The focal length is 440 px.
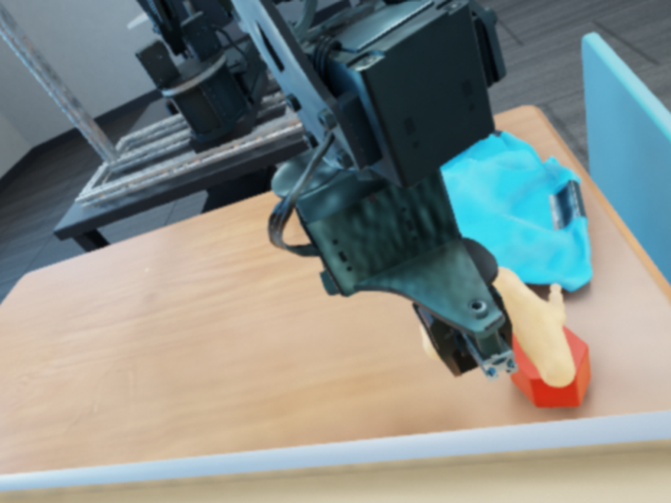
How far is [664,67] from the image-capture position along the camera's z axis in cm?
150.5

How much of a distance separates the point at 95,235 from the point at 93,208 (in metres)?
0.058

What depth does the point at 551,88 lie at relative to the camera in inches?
65.00

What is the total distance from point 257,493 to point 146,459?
258 mm

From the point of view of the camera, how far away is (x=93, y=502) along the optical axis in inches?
3.56

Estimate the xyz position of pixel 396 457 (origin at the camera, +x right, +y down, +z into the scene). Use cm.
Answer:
(0.9, 3.1, 7.1)

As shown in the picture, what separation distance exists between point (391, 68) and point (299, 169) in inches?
2.28

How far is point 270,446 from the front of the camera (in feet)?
0.876

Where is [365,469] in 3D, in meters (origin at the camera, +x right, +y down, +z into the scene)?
(0.004, 0.035, 0.075)

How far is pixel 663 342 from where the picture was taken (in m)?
0.236

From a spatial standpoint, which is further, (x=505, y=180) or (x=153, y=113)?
(x=153, y=113)

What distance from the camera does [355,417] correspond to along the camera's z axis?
10.30 inches

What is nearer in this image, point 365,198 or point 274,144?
point 365,198

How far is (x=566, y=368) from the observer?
6.73 inches

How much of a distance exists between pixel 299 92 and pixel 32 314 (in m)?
0.529

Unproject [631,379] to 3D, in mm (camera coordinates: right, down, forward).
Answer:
(136, 59, 229)

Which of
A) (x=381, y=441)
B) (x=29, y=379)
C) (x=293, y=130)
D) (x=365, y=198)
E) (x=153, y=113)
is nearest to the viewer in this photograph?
(x=381, y=441)

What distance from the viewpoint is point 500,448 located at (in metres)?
0.068

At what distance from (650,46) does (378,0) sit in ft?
6.344

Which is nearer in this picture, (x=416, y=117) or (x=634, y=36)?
(x=416, y=117)

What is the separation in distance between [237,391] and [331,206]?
212mm

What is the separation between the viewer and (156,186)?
23.96 inches

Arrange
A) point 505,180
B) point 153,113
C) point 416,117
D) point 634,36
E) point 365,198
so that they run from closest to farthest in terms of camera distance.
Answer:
point 416,117 < point 365,198 < point 505,180 < point 153,113 < point 634,36
